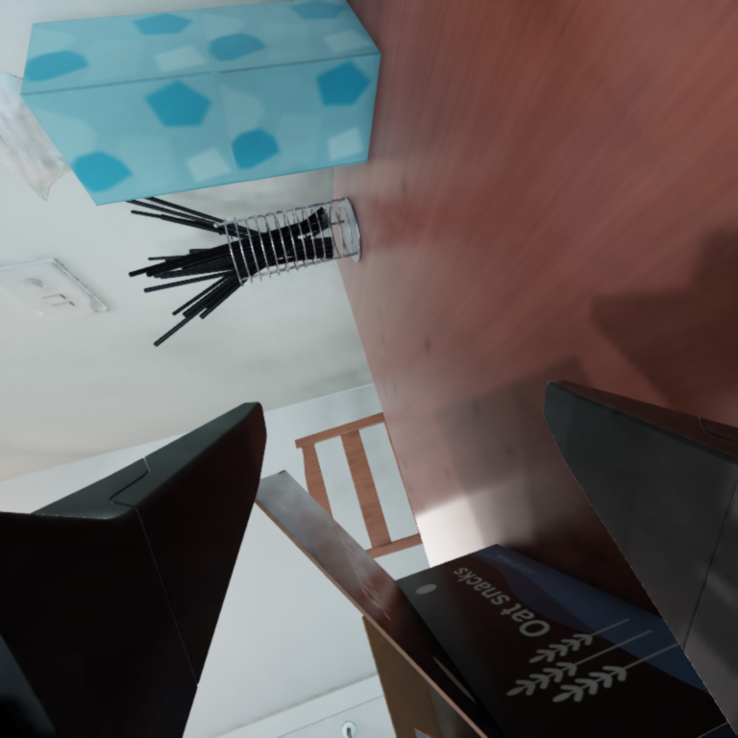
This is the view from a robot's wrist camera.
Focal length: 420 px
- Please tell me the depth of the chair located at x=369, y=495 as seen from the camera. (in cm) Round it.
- about 129 cm
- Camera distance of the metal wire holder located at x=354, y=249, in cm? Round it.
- about 57 cm
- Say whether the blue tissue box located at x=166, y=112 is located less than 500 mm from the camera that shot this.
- yep
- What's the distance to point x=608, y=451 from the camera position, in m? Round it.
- about 0.08 m
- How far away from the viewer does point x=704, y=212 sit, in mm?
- about 123 mm
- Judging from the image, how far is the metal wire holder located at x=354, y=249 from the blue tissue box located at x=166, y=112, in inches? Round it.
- about 11 in
